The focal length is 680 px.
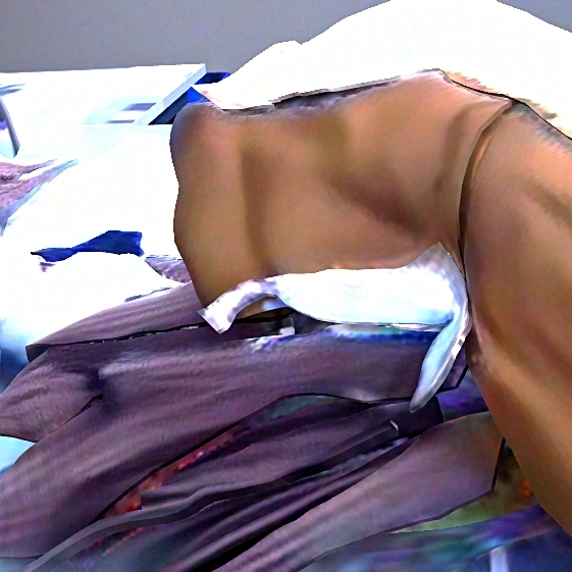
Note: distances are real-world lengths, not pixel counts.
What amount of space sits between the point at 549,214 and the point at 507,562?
0.512 ft

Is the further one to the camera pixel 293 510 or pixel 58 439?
pixel 58 439

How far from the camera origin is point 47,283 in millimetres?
519

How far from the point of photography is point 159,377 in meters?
0.341

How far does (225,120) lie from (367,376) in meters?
0.170

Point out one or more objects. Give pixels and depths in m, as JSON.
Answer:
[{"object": "pointed purple fabric", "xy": [132, 427], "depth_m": 0.335}]

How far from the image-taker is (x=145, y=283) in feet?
1.731

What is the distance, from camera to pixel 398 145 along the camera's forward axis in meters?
0.301

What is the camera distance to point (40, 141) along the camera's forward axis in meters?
1.046

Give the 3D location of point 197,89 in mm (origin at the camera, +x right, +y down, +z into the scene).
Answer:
(-53, -116, 396)

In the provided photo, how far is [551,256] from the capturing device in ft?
0.764

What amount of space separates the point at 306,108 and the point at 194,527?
0.212 metres

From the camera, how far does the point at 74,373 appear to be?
1.172ft

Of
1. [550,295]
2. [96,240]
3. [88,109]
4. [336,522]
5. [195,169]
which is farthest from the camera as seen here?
[88,109]

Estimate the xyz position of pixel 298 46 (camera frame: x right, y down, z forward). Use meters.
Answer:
(0.007, -0.140, 0.393)

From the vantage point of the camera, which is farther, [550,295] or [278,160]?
[278,160]

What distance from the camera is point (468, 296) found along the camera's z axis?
0.277 m

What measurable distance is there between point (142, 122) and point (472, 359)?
0.984 m
